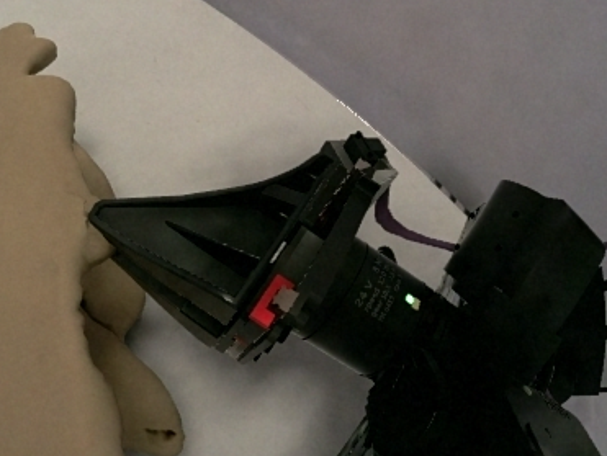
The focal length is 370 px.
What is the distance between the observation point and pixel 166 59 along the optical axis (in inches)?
15.17

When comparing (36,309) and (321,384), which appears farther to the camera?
(321,384)

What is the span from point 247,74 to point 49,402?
421 mm

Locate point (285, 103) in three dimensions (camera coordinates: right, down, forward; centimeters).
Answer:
(-2.0, -15.0, 42.7)

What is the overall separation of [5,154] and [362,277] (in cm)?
18.0

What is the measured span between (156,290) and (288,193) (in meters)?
0.075

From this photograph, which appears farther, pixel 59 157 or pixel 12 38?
pixel 12 38

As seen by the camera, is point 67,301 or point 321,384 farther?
point 321,384

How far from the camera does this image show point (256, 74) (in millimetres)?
436

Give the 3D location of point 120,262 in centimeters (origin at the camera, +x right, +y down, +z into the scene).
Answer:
(-8.2, 1.7, 15.1)

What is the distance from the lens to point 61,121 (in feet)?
0.491

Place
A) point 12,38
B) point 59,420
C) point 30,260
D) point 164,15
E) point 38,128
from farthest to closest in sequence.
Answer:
1. point 164,15
2. point 12,38
3. point 38,128
4. point 30,260
5. point 59,420

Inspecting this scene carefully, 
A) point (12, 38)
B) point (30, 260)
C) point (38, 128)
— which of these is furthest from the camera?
point (12, 38)

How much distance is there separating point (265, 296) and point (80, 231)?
3.23 inches

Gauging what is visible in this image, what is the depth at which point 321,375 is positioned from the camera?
0.919 feet

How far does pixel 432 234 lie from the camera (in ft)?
1.372

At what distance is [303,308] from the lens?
136 mm

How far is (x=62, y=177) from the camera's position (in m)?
0.143

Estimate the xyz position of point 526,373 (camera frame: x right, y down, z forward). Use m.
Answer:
(0.103, 0.068, 0.140)

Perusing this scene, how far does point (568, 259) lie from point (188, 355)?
238mm

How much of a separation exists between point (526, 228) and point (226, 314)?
13.5 centimetres

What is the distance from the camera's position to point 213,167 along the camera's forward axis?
13.22 inches

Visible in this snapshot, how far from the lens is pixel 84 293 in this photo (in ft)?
0.684
